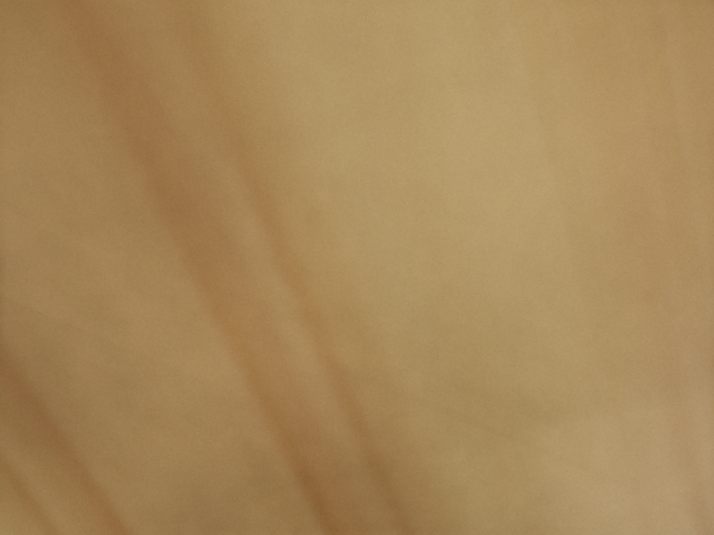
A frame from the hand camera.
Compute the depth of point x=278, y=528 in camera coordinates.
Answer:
Approximately 0.140m
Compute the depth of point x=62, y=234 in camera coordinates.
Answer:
Approximately 0.112m
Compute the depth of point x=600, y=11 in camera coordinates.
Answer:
Approximately 0.094m
